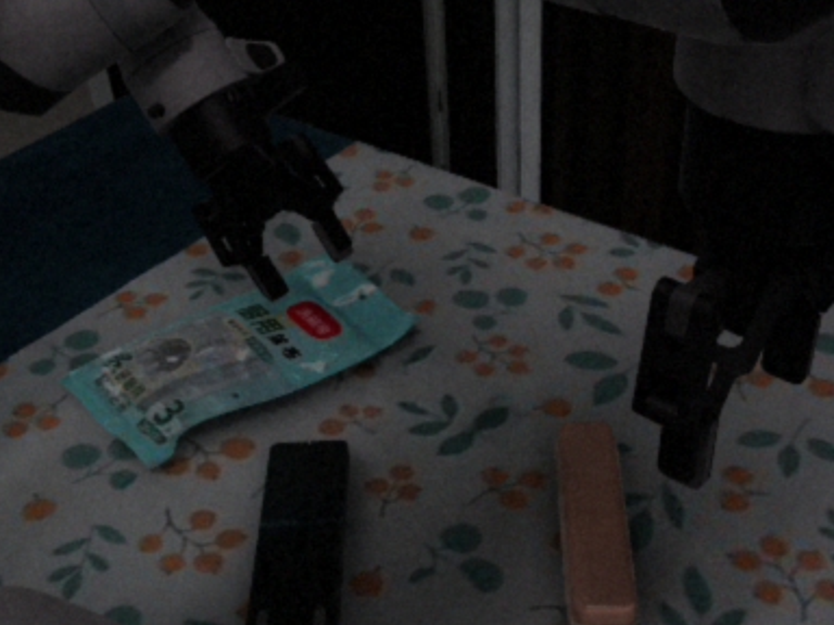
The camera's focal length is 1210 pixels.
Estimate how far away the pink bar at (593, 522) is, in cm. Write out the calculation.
Physical size: about 4.3 cm
Endpoints: (564, 525), (625, 520)
Apparent size = sqrt((625 - 564)^2 + (525 - 520)^2) = 61 px
Depth = focal length * physical size / apparent size = 1210 * 4.3 / 61 = 85.3 cm
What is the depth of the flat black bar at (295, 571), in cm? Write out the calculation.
Physical size: about 6.3 cm
Endpoints: (254, 569), (342, 574)
Apparent size = sqrt((342 - 254)^2 + (574 - 569)^2) = 88 px
Depth = focal length * physical size / apparent size = 1210 * 6.3 / 88 = 86.6 cm
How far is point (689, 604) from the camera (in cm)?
83.7
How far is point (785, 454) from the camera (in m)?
0.947
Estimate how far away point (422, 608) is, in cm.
84.4
